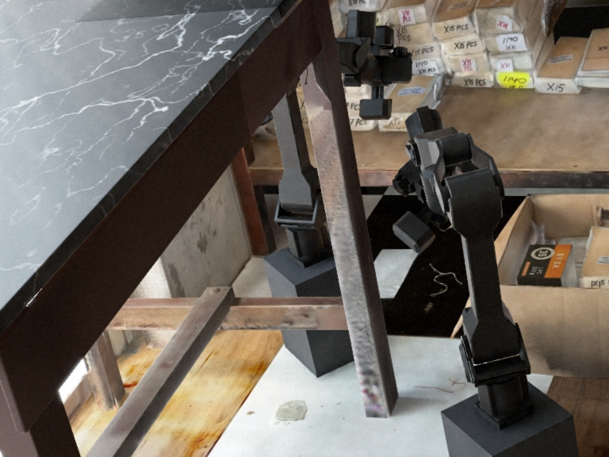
Quick one: depth of the packet seen at (495, 44)?
(1) 13.04 m
(2) 2.98 m
(3) 6.23 m
(4) 27.27 m
2
Which one is more in the foreground, the flat rectangular package seen at (553, 74) or the spot at (530, 398)?
(1) the spot at (530, 398)
(2) the flat rectangular package seen at (553, 74)
1
Not the pixel distance, the real one: how far is the spot at (410, 24) from the scrap seen at (299, 412)?
(1) 4.36 m
(2) 2.05 m
(3) 0.97 m
3
If I'm looking through this camera, how far away is the scrap seen at (299, 412)?
(1) 2.49 m
(2) 4.75 m
1
What depth does the camera see the spot at (425, 207) at?
(1) 16.71 m
(2) 2.24 m
(3) 8.55 m
(4) 4.37 m
2
distance camera the spot at (598, 262)
(1) 16.84 m
(2) 4.69 m
(3) 8.89 m
(4) 2.48 m
4
Estimate the camera's range to the spot at (415, 132).
(1) 2.16 m
(2) 1.28 m
(3) 3.67 m
(4) 0.75 m
1
